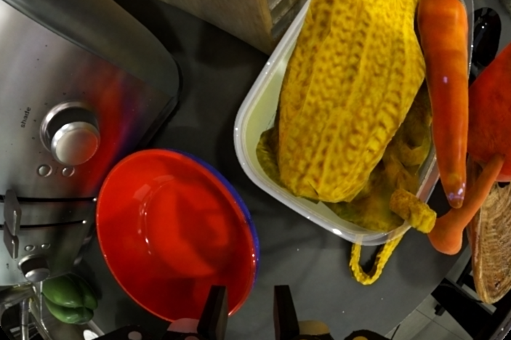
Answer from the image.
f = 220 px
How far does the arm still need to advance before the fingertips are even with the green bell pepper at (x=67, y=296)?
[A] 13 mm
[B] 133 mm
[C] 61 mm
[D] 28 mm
[C] 61 mm
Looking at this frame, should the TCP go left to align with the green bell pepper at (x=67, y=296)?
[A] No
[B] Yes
[B] Yes
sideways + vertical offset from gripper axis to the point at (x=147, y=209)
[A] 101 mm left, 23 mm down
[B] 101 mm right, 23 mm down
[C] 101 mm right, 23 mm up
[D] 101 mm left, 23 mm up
[D] 101 mm left, 23 mm up
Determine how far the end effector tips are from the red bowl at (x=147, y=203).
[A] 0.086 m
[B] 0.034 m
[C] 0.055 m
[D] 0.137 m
[D] 0.137 m
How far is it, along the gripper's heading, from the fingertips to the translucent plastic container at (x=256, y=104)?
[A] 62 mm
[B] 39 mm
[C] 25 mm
[C] 25 mm
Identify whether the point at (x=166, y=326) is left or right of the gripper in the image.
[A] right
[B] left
[B] left
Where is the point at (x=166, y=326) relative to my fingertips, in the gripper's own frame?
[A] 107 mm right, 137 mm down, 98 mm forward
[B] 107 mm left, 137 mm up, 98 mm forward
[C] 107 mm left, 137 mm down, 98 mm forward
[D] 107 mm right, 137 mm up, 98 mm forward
[C] 107 mm left, 137 mm down, 98 mm forward
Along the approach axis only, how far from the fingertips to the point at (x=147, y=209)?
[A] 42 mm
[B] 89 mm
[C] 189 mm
[B] 89 mm
